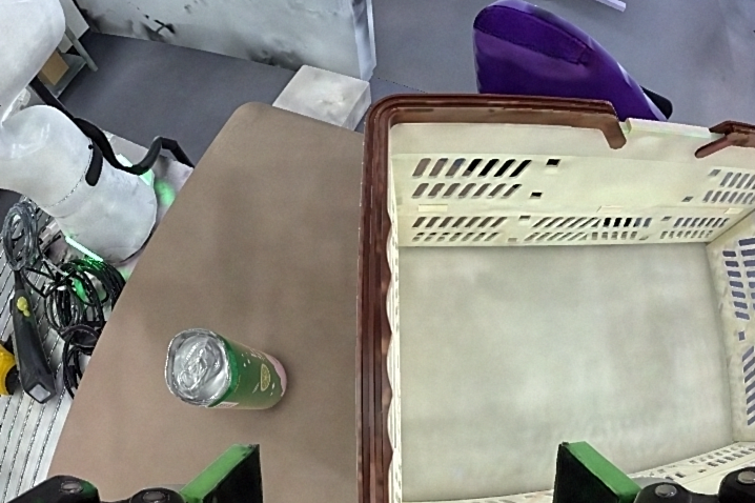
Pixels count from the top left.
Operator: If I want the jaws centered on the cream basket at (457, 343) vertically in the wrist view, how far up or down do I go? Give it in centimeters.
Robot: up: 1.0 centimeters
Operator: gap between jaw tips and the green drink can at (208, 358)? Give it in centimeters.
Robot: 17.8 centimeters
Operator: Is point (267, 476) less than 20 centimeters away from the gripper tips or not? Answer yes or no.
Robot: no
Operator: Tell me the sideways distance I'd have to cover to line up with the cream basket. Give it in centimeters.
Robot: right: 4.7 centimeters
